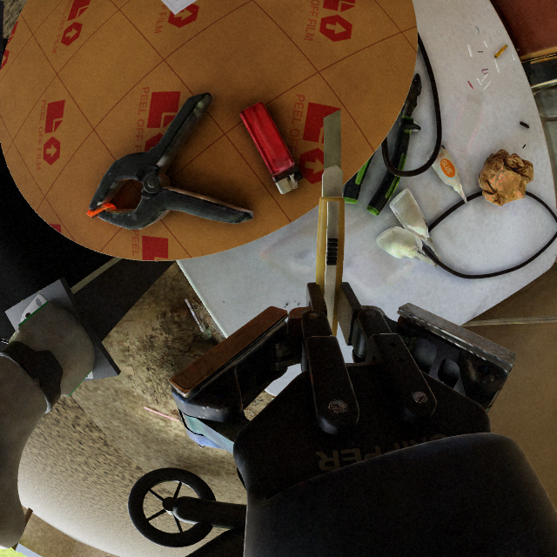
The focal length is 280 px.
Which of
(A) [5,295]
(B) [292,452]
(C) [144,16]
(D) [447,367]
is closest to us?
(B) [292,452]

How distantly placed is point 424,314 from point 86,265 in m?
1.19

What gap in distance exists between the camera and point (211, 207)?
210mm

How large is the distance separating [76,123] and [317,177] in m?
0.24

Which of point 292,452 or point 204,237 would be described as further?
point 204,237

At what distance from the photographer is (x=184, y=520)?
101.7 centimetres

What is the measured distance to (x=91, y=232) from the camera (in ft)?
0.78

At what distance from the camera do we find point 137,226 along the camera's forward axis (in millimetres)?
212

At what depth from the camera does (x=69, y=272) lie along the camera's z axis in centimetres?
89.8

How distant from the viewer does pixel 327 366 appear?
0.281 feet

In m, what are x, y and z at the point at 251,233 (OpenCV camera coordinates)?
(-0.024, -0.039, 0.242)

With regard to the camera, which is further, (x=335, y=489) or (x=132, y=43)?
(x=132, y=43)

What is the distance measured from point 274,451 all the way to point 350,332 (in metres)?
0.08

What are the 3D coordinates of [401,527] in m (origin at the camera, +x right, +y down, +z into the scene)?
(0.017, 0.035, 0.025)

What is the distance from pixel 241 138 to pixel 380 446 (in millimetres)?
227

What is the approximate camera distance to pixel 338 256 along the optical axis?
0.15 meters

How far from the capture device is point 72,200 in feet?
0.74
